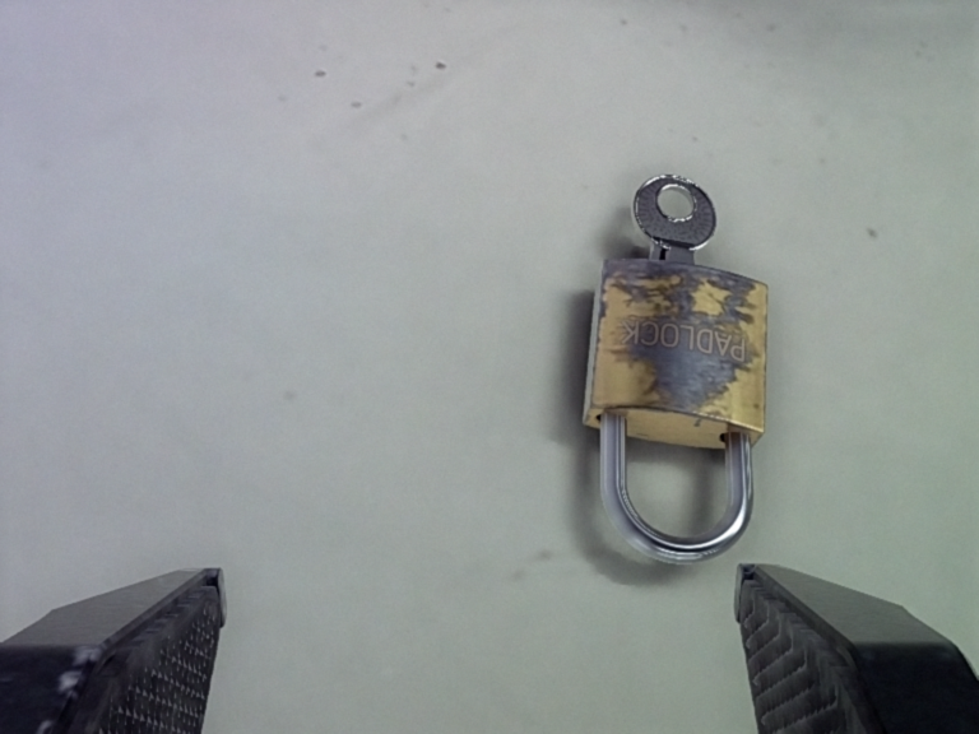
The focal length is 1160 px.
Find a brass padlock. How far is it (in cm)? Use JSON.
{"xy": [677, 348], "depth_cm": 16.1}
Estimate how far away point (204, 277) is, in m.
0.167
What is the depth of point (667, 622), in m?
0.157
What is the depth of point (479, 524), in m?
0.158
